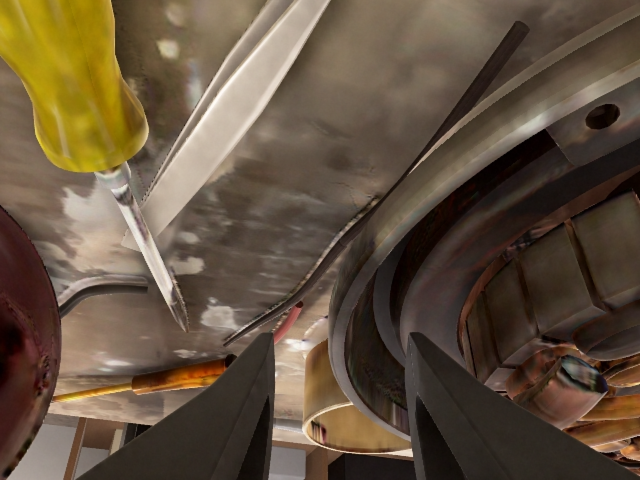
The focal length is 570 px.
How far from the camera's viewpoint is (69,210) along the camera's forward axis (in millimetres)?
173

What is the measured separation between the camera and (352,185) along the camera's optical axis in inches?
6.49

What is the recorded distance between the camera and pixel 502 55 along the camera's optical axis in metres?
0.126

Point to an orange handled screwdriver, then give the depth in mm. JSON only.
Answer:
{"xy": [189, 379], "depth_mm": 246}

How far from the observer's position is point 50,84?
0.110m

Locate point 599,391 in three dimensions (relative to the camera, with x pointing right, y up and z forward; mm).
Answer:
(51, -28, 104)

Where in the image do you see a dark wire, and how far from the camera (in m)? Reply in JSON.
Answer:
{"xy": [474, 93], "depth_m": 0.134}

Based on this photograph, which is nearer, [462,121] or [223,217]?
[462,121]

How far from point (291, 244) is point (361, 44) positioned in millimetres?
76

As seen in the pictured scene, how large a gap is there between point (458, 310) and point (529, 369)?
0.027m

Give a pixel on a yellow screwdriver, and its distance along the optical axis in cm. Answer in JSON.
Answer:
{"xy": [60, 34], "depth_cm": 10.1}

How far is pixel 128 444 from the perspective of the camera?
0.076m

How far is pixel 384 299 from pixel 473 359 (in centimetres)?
2.7

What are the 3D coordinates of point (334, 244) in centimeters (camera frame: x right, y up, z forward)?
(0.5, -0.1, 18.5)

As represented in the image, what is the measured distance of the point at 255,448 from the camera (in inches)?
4.54

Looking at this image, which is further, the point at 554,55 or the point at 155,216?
the point at 155,216

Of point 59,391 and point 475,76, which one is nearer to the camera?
point 475,76

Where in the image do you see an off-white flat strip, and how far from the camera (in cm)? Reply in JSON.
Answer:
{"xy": [289, 22], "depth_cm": 10.6}

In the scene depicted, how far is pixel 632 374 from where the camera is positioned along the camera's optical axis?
117 mm

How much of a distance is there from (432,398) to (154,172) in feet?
0.328

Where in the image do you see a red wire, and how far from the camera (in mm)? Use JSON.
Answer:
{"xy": [293, 314], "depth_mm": 213}

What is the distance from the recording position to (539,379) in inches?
4.63
